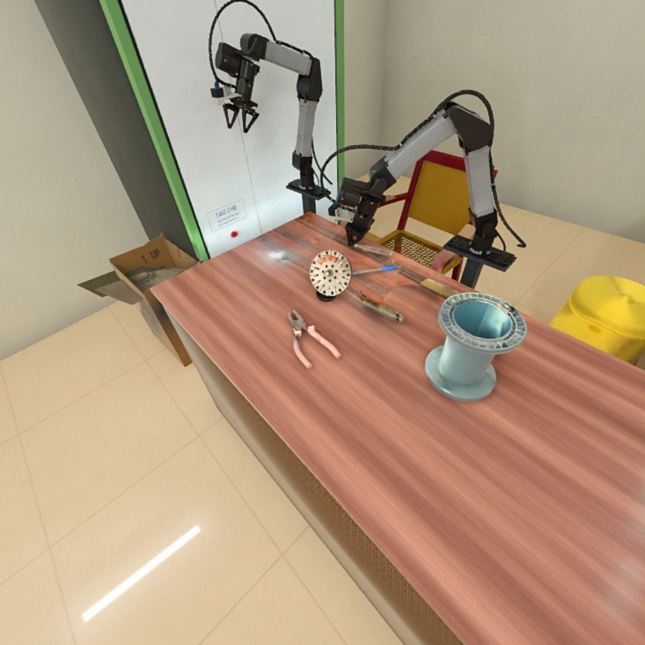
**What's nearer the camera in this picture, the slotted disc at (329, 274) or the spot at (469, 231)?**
the slotted disc at (329, 274)

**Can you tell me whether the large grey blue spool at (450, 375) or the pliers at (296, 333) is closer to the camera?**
the large grey blue spool

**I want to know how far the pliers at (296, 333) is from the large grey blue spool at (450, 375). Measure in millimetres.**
374 mm

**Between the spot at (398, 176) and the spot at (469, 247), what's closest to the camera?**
the spot at (398, 176)

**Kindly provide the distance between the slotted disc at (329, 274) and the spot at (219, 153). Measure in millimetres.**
821 mm

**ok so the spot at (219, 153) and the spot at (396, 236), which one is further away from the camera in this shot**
the spot at (396, 236)

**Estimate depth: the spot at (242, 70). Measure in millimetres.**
1055 mm

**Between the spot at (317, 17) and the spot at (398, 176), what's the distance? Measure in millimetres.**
1004 mm

